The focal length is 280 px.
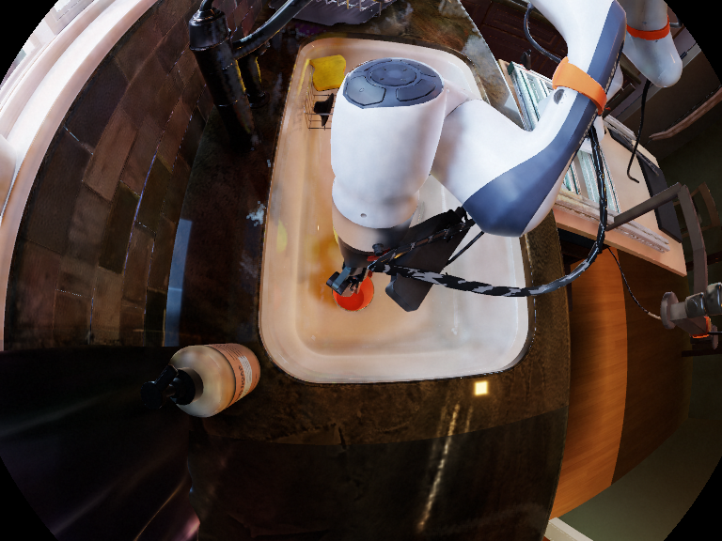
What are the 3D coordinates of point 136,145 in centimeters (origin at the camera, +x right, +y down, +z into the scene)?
(-26.2, -14.7, 23.0)

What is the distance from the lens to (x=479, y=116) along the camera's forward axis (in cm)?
19.7

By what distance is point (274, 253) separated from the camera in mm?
398

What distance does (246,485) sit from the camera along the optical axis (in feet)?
0.920

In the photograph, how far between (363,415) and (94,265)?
0.351 m

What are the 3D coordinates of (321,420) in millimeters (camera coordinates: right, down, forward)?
(-50, 188, 315)

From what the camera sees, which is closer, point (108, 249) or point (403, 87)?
point (403, 87)

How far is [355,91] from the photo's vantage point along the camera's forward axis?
6.28 inches

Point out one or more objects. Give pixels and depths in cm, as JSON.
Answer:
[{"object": "yellow sponge", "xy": [329, 79], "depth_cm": 50.8}, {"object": "black faucet", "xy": [207, 28], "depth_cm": 17.6}, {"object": "hand soap bottle", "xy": [227, 382], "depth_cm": 20.7}, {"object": "dark faucet spout", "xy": [243, 48], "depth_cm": 23.3}]

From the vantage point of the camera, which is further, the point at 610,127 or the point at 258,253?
the point at 610,127

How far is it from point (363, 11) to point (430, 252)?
68.5 centimetres

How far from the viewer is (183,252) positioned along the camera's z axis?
1.131 feet

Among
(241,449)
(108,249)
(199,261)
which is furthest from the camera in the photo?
(199,261)

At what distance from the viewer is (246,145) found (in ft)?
1.232

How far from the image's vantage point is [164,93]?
257 millimetres

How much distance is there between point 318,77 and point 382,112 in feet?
1.617

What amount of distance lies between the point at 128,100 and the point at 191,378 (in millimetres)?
300

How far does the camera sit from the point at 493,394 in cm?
34.1
